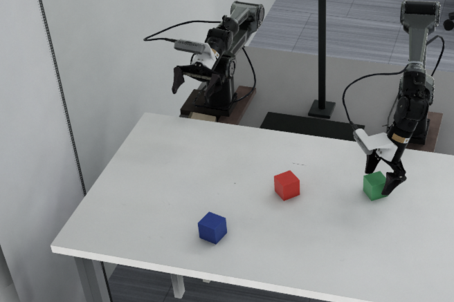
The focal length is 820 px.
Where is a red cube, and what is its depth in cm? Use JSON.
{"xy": [283, 183], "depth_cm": 213.0}
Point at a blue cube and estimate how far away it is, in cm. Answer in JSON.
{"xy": [216, 231], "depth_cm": 200.9}
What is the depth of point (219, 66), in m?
2.39
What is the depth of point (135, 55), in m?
2.91
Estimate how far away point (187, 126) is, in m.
2.41
